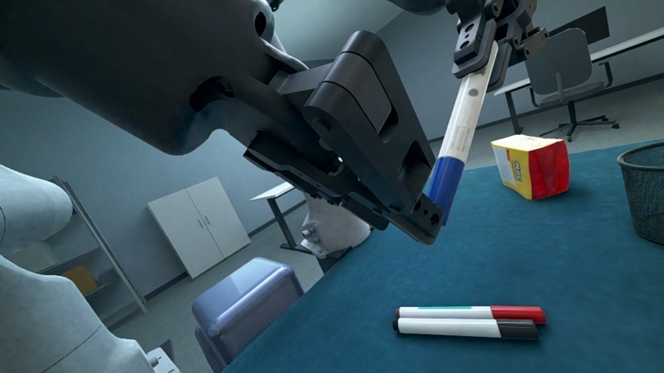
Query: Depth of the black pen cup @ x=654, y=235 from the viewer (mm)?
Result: That's 256 mm.
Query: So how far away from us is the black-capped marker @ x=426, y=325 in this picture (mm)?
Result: Depth: 259 mm.
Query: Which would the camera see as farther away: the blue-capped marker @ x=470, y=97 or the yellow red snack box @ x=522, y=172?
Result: My answer is the yellow red snack box.
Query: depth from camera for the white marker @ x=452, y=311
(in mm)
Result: It's about 261 mm away.
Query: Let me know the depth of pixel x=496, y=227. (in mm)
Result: 398 mm from the camera.
